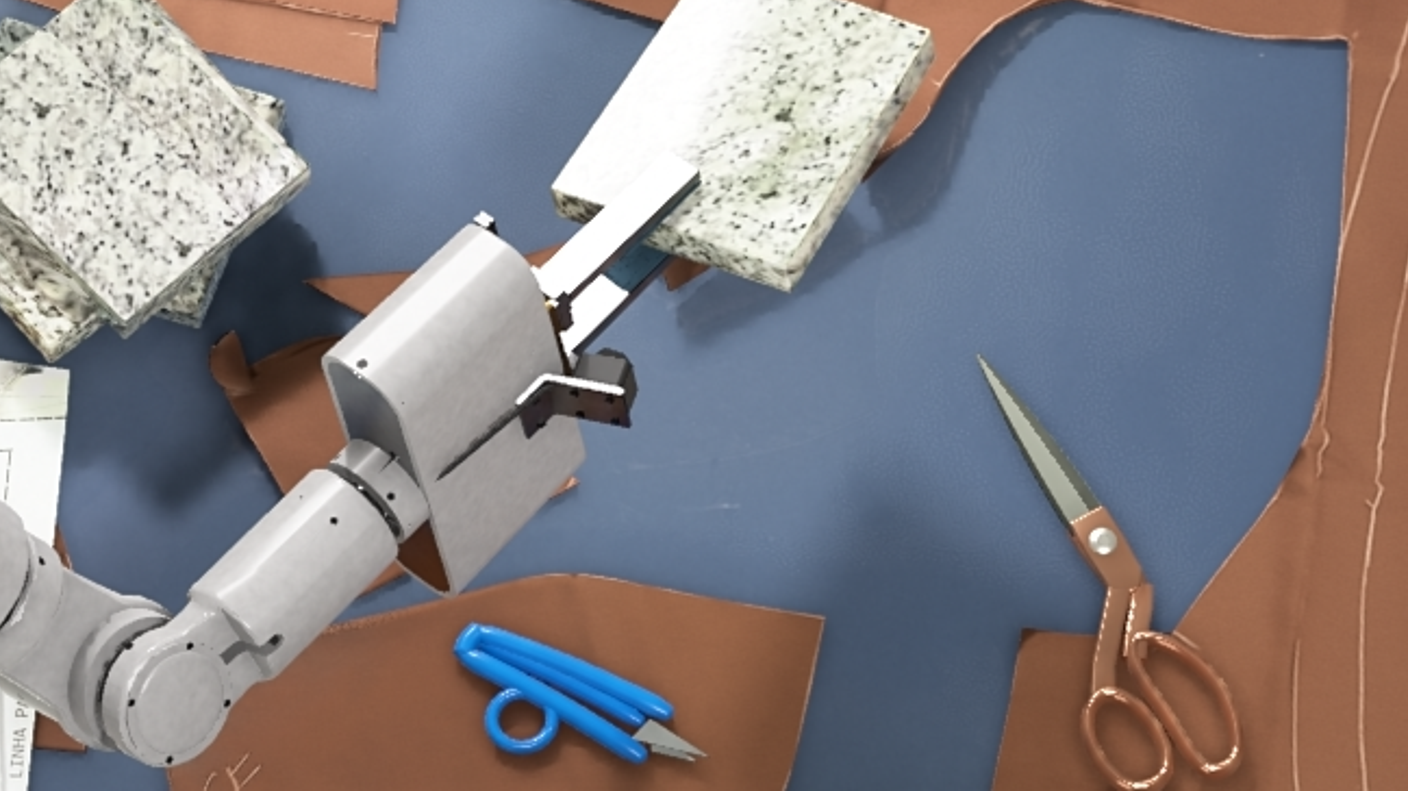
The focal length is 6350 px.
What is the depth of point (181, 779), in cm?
282.9
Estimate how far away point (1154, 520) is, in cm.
289.1
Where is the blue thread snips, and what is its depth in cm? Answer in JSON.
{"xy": [592, 687], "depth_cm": 284.4}
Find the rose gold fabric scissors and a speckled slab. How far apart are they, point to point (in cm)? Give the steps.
Rose gold fabric scissors: pixel (1117, 570), depth ≈ 287.0 cm
Speckled slab: pixel (105, 155), depth ≈ 290.1 cm
Difference in the image plane ≈ 49.6 cm
Depth difference = 290.1 - 287.0 = 3.1 cm
Total distance = √(difference in the image plane² + depth difference²) = √(49.6² + 3.1²) = 49.7 cm
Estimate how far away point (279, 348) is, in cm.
292.8
